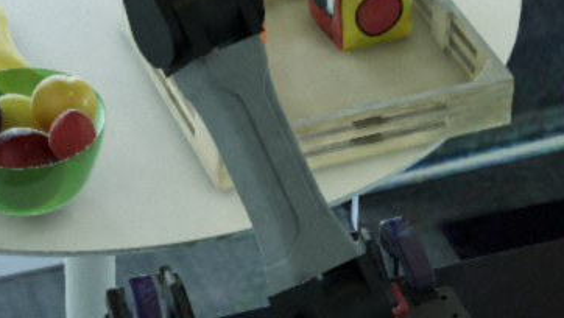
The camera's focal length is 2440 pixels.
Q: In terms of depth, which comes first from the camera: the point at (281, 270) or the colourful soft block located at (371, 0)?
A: The nearer one is the point at (281, 270).
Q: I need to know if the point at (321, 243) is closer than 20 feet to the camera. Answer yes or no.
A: Yes.
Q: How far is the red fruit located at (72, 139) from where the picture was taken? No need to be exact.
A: 7 feet or so.
